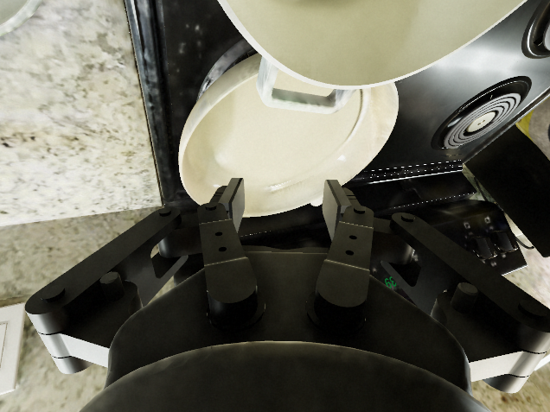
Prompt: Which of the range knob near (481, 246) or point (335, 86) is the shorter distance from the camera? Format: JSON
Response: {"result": "point (335, 86)"}

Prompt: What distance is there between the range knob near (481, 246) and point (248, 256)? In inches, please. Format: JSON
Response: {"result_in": 25.6}

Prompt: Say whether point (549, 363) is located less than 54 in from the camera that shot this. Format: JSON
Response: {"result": true}

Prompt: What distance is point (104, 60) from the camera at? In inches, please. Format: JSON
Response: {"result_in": 11.2}

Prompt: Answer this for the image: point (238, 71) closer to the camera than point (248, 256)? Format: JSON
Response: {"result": false}

